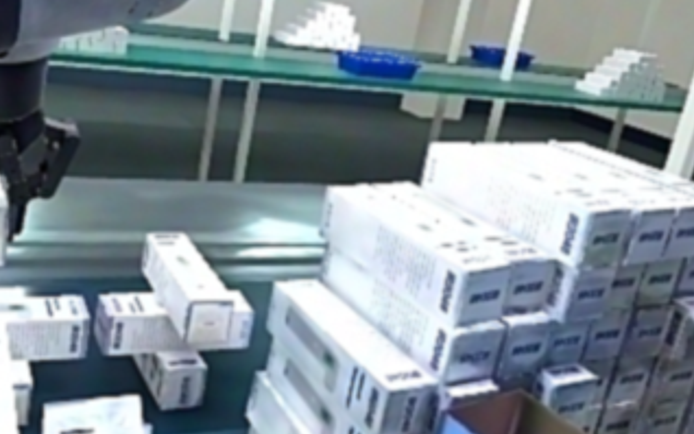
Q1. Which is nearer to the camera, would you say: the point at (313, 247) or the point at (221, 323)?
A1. Closer: the point at (221, 323)

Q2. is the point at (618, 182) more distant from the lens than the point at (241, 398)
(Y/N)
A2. N

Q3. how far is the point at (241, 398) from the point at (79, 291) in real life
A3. They're about 29.5 cm apart.

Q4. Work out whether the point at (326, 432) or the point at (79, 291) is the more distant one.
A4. The more distant is the point at (79, 291).

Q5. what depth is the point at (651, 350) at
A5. Estimated at 74.4 cm.

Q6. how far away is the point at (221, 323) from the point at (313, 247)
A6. approx 55.9 cm

